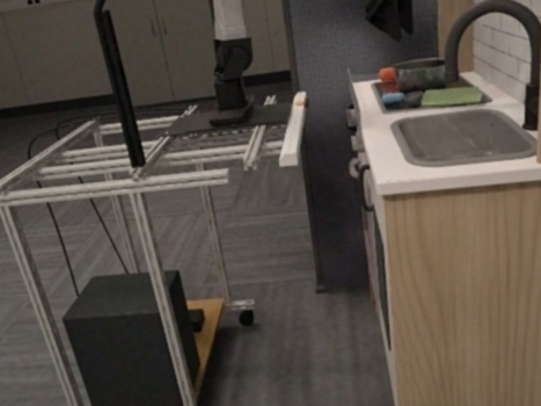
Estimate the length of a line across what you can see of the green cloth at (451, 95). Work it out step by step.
Real span ≈ 10.5 cm
Endpoints: (421, 98), (481, 94)
Span in the image = √((481 − 421)² + (98 − 94)²) = 60 px
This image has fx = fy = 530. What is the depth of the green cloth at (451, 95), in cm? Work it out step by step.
Depth = focal length × real span ÷ span in the image = 530 × 10.5 ÷ 60 = 92.8 cm
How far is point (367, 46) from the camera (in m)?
1.352
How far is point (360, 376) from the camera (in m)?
1.273
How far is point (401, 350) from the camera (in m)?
0.809
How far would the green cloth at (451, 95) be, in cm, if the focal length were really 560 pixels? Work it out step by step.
Depth = focal length × real span ÷ span in the image = 560 × 10.5 ÷ 60 = 98.0 cm
